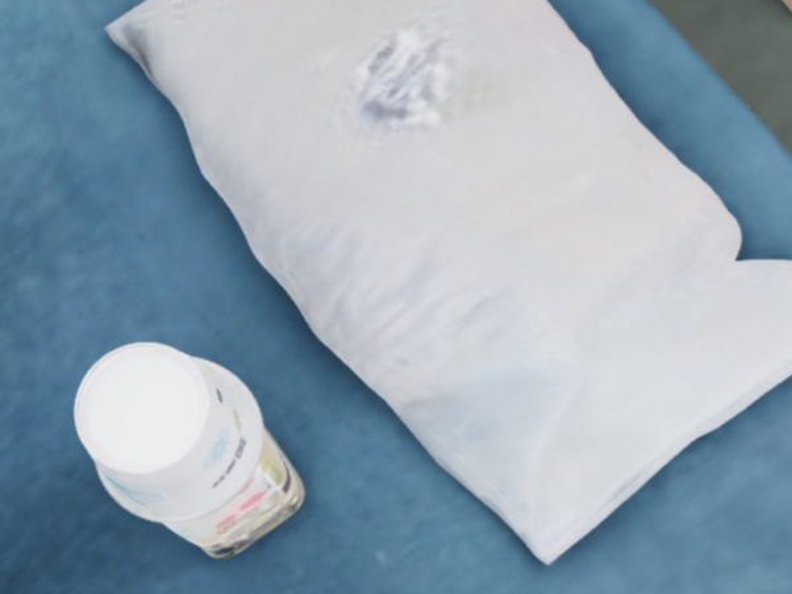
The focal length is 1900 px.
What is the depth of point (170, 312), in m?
0.980
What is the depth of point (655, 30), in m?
1.044
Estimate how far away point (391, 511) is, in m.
0.953
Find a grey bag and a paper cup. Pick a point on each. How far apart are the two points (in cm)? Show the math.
Grey bag: pixel (351, 73), depth ≈ 97.4 cm
Paper cup: pixel (153, 408), depth ≈ 75.3 cm
Offset in the image plane ≈ 15.6 cm
Depth offset = 97.4 - 75.3 = 22.1 cm
Distance = sqrt(offset in the image plane^2 + depth offset^2) = sqrt(15.6^2 + 22.1^2) = 27.1 cm
